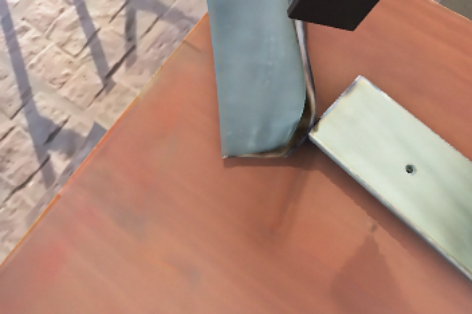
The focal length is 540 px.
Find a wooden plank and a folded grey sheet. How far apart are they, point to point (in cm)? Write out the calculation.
Wooden plank: at (467, 200), depth ≈ 28.2 cm
Folded grey sheet: at (255, 90), depth ≈ 30.9 cm
Offset across the image ≈ 12.4 cm
Depth offset = 30.9 - 28.2 = 2.7 cm
Straight-line distance = √(offset across the image² + depth offset²) = √(12.4² + 2.7²) = 12.7 cm
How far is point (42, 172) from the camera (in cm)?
110.5
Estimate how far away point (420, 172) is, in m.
0.29
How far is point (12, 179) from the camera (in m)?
1.10
